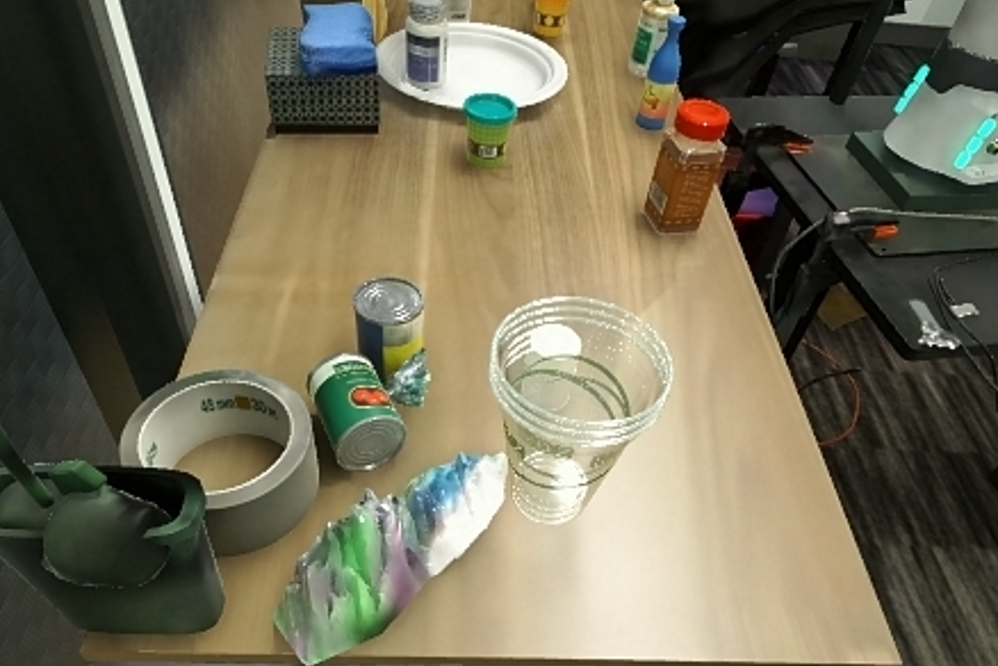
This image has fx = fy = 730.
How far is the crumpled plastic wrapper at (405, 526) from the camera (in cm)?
43.1
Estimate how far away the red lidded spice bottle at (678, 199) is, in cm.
63.2
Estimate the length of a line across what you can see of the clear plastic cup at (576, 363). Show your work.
Actual span: about 9.5 cm
Opposite edges: (492, 363), (673, 363)
Span in pixels = 673 - 492 = 181 px
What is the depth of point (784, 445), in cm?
51.6
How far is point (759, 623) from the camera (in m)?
0.42
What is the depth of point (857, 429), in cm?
201.7
